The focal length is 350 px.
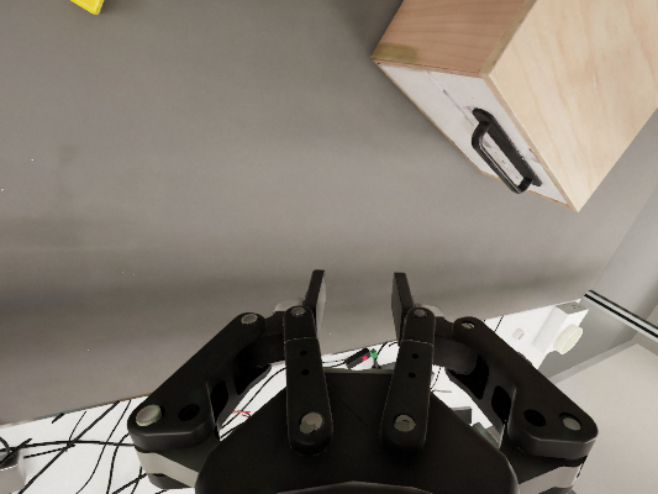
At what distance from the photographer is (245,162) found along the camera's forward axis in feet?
1.50

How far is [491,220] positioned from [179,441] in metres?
0.81

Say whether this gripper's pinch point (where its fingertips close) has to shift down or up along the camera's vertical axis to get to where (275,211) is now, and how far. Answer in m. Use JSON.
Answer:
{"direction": "up", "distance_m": 0.072}

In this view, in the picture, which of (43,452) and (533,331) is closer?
(43,452)

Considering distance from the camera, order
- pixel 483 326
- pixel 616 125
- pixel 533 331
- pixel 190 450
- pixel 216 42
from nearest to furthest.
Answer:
pixel 190 450 → pixel 483 326 → pixel 216 42 → pixel 616 125 → pixel 533 331

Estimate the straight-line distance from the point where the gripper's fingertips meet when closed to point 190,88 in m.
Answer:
0.33

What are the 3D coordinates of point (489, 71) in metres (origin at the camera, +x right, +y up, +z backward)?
(0.149, 0.163, -0.311)

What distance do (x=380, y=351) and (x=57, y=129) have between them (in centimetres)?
71.5

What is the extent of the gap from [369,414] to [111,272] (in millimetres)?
446

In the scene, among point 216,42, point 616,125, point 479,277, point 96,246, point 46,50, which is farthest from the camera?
point 479,277

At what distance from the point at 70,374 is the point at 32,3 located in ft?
1.40

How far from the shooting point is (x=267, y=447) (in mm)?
94

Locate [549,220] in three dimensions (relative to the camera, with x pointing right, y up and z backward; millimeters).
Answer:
(608, 73, -908)

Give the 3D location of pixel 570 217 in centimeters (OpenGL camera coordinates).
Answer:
(70.7, 8.4, -96.0)

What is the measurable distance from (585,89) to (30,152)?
0.60 meters

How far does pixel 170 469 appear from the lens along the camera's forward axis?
0.334 feet

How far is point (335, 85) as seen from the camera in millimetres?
462

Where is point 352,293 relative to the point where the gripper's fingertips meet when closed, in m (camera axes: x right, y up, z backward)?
(0.032, -0.070, -0.483)

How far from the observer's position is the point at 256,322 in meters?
0.14

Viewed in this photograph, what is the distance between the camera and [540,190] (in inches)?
21.67

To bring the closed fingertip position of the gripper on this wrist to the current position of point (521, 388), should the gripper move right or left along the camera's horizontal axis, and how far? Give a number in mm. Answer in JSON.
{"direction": "right", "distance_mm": 46}

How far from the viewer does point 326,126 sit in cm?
48.4

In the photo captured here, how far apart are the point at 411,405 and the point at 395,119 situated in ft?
1.65

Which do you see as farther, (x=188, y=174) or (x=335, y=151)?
(x=335, y=151)

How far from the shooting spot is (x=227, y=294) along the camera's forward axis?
1.780ft

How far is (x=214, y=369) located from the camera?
0.12 m

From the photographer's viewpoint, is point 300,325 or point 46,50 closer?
point 300,325
